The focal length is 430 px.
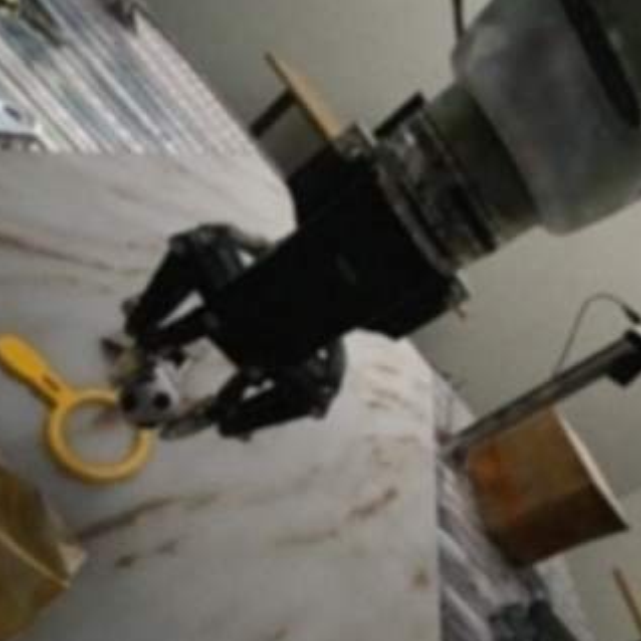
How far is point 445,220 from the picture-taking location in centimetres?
16.2

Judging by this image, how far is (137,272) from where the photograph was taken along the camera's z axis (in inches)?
16.48

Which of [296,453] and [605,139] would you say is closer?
[605,139]

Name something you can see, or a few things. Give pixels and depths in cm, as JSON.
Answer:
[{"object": "brown box", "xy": [517, 469], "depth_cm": 70.3}, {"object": "yellow bubble ring", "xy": [23, 354], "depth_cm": 28.7}]

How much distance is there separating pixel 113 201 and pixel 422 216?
1.256ft

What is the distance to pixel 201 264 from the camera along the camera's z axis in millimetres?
211

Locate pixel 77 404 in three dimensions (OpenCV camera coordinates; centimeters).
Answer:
(-15.0, 5.6, 29.7)

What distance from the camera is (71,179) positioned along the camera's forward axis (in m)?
0.429

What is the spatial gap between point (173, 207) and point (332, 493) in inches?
14.71

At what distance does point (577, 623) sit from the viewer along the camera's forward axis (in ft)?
2.454

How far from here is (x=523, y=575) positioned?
2.194ft

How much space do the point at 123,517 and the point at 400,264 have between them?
0.229 m

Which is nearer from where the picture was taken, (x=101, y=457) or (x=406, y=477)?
(x=101, y=457)

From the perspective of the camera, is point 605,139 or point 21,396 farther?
point 21,396

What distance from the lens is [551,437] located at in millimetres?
702

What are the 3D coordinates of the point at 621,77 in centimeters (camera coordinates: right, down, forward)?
(7.3, -5.8, 9.4)

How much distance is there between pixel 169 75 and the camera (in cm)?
79.6

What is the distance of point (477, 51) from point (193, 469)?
31.3 cm
